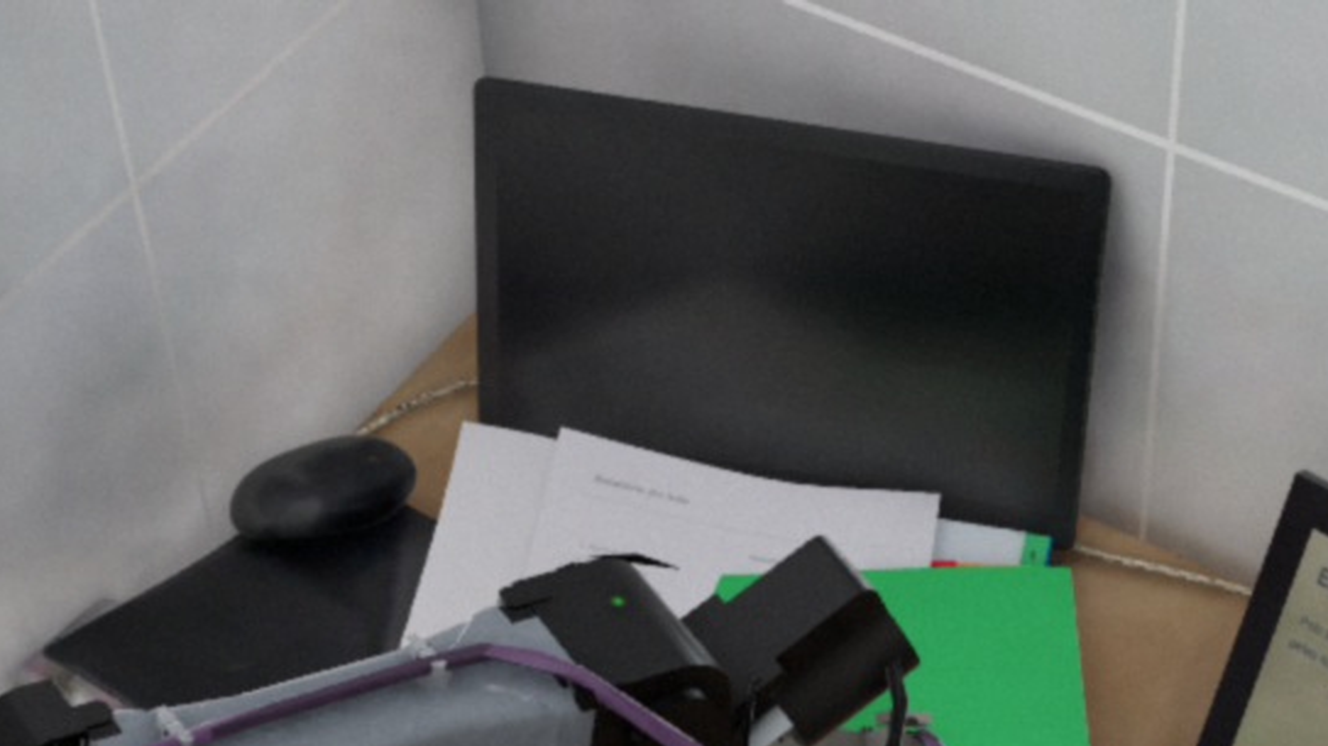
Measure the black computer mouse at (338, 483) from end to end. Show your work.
True size ≈ 10.0 cm
Edges: (230, 499), (415, 473)
Apparent size = √((415 − 230)² + (499 − 473)²) = 187 px
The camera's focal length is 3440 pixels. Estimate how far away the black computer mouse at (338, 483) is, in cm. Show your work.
Depth = focal length × true size / apparent size = 3440 × 10.0 / 187 = 184.0 cm
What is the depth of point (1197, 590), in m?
1.873
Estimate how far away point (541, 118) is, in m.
1.789
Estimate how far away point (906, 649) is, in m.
1.372
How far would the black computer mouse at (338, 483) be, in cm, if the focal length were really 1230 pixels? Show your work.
Depth = focal length × true size / apparent size = 1230 × 10.0 / 187 = 65.8 cm
